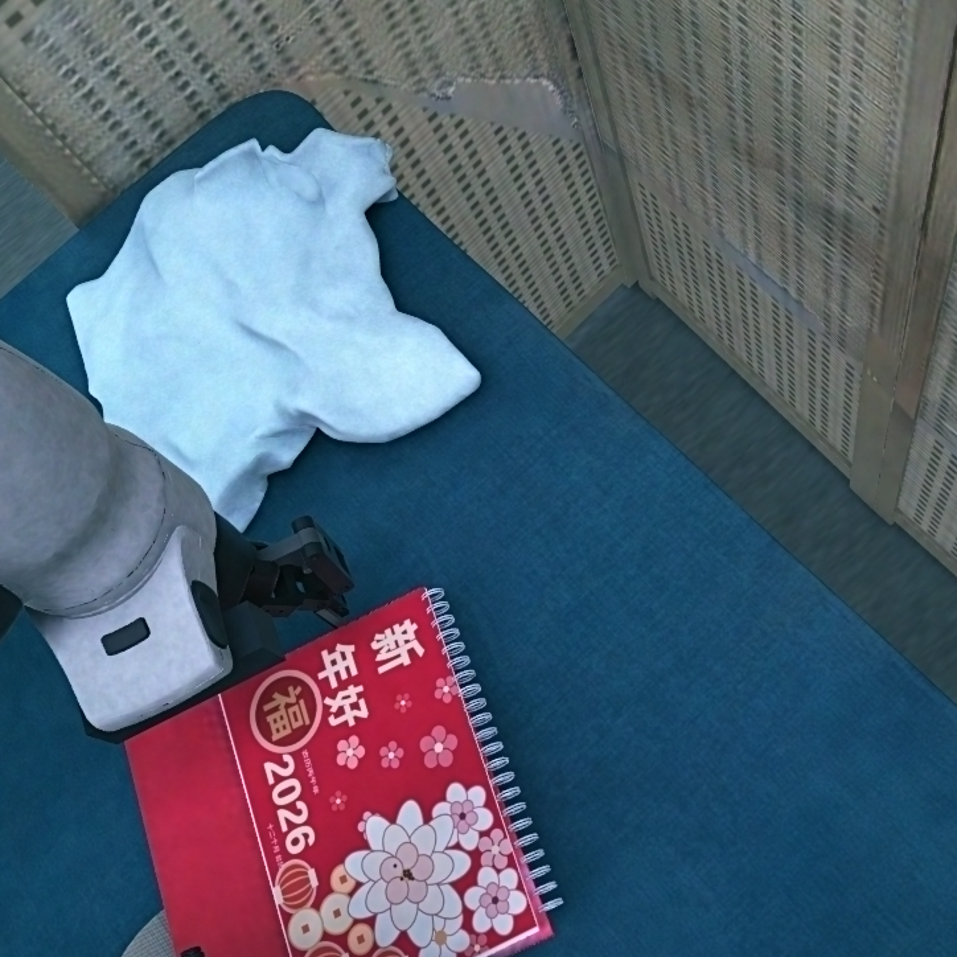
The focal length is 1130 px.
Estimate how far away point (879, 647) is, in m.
0.697
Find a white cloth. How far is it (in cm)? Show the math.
Location: (246, 242)
Edges: (103, 414), (379, 252)
Span in pixels = √((379 - 103)² + (414 - 252)²) = 320 px
Physical span ≈ 23.4 cm
Distance = focal length × physical span / span in pixels = 1130 × 23.4 / 320 = 82.6 cm
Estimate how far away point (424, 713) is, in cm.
65.7
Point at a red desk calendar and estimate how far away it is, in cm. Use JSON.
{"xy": [395, 878], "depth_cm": 62.7}
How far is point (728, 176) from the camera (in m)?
1.135
